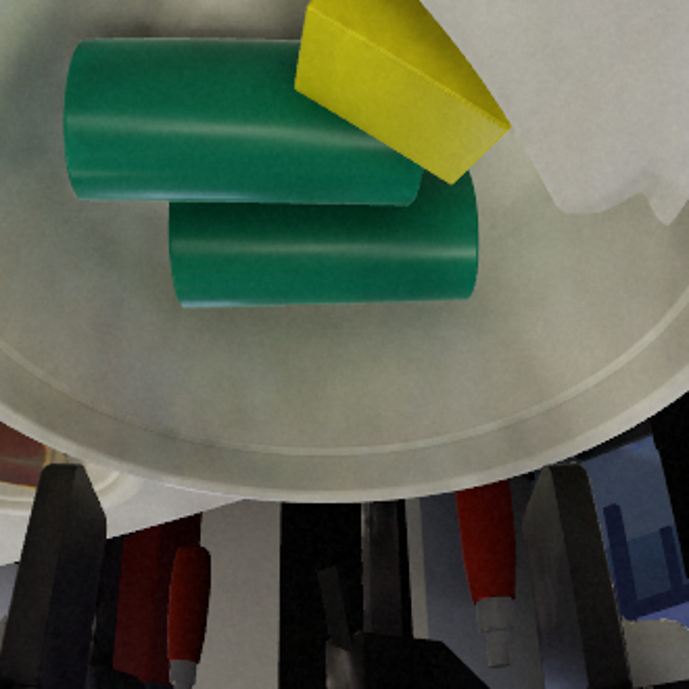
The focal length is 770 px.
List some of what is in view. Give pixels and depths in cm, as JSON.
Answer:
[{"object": "green block", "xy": [184, 128], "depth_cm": 11.7}]

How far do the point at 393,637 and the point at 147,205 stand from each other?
17.6 centimetres

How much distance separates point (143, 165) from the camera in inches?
4.72

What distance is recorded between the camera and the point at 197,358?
0.571 ft

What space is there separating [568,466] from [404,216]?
58mm

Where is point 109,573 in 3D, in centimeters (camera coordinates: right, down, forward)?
(-13.1, 13.2, 41.1)

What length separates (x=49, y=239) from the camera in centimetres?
14.7

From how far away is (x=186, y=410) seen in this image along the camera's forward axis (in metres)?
0.169

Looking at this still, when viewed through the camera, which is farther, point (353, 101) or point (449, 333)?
point (449, 333)

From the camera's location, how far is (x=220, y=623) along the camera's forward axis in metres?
1.794

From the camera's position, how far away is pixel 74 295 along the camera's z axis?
15.4 cm

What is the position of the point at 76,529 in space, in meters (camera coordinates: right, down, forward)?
(-0.041, 0.029, 0.111)

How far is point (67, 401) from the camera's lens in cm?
15.2

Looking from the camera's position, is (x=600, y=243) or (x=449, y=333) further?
(x=449, y=333)

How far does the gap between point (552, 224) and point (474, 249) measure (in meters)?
0.027

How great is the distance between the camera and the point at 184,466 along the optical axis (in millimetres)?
168

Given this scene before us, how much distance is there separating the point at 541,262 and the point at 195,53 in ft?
0.288
